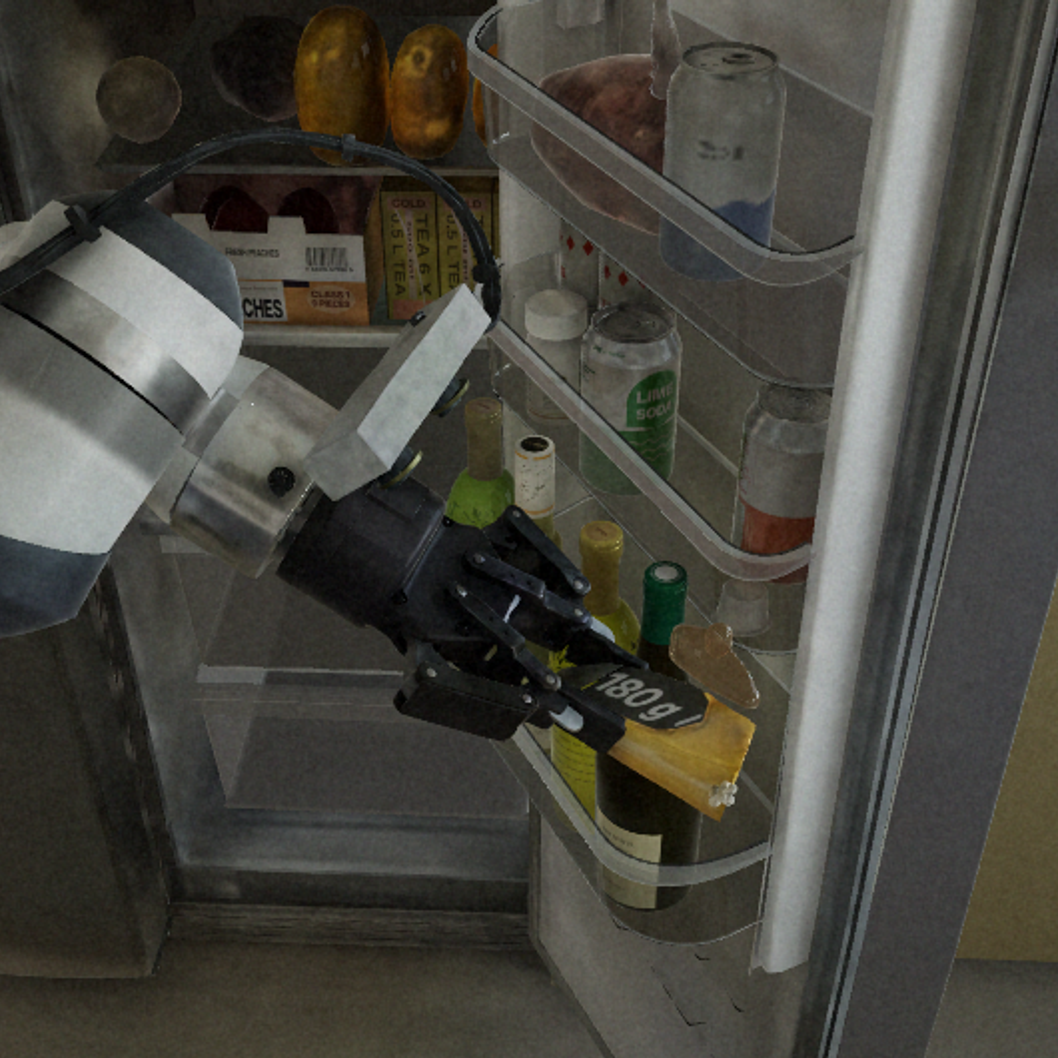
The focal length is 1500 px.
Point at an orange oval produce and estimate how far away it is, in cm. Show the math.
Position in the image: (416, 96)
Edges: (429, 23), (429, 157)
Span in pixels = 157 - 23 = 134 px
Actual span ~ 11.0 cm
Depth = focal length * actual span / span in pixels = 1500 * 11.0 / 134 = 123.1 cm
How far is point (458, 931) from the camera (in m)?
1.814
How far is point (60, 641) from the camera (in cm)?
143.0
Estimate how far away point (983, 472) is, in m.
0.811
